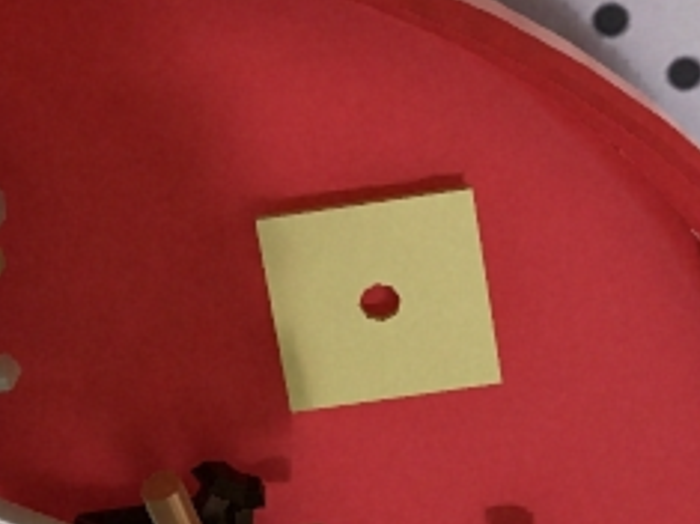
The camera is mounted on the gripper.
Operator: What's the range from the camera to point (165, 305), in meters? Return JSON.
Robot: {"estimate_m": 0.200}
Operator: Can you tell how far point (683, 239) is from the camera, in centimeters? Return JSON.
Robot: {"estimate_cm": 19.7}
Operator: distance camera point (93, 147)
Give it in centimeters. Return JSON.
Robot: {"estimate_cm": 19.4}
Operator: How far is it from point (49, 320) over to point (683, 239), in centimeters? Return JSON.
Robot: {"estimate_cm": 4.8}
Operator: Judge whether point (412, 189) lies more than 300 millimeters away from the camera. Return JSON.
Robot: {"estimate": false}
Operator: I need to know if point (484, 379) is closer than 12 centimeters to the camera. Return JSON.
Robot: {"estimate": false}
